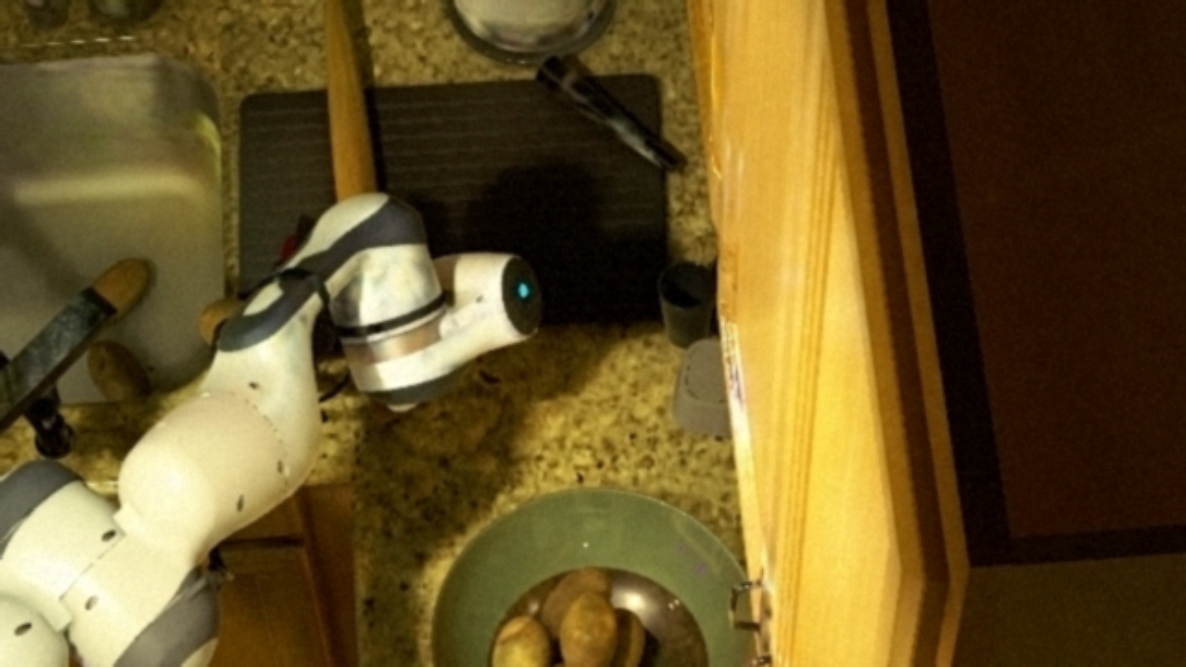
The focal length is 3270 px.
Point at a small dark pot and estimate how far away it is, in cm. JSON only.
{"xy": [684, 327], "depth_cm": 311.3}
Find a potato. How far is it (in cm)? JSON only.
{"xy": [582, 623], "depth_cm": 291.4}
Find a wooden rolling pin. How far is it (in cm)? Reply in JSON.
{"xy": [351, 106], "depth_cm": 324.2}
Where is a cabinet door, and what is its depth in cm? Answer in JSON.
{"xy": [853, 438], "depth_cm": 170.6}
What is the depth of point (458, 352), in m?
2.801
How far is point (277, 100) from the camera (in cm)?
329.9
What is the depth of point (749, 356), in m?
2.417
